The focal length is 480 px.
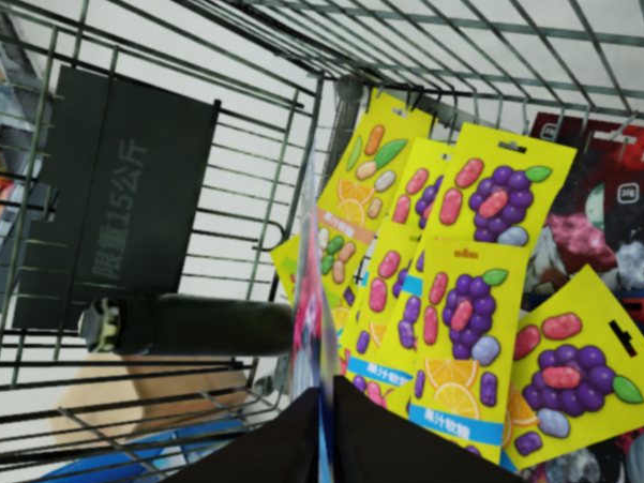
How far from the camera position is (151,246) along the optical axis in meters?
0.52

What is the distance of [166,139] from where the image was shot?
1.666ft

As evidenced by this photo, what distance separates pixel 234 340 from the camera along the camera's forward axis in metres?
0.53

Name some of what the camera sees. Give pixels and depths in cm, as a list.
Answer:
- black cylinder (263, 329): 55.3 cm
- grey wire shopping cart (106, 137): 48.2 cm

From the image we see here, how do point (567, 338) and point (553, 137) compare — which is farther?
point (553, 137)

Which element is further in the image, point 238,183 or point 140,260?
point 238,183

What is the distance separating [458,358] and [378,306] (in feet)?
0.35

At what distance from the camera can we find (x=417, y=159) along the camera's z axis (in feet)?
1.57

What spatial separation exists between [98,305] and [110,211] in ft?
0.33

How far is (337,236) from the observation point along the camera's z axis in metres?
0.54

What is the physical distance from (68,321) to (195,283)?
90.0 cm

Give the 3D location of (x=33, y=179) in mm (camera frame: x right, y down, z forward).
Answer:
(-279, -60, 470)

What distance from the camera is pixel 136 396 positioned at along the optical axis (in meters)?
1.00

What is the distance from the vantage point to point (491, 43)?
908 millimetres

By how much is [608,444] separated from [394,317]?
0.20 metres

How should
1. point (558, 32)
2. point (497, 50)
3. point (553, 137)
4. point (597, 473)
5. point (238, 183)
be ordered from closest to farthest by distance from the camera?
1. point (558, 32)
2. point (597, 473)
3. point (553, 137)
4. point (497, 50)
5. point (238, 183)

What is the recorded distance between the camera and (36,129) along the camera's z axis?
1.467 feet

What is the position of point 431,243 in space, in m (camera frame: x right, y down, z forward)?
(0.097, 0.002, 0.424)
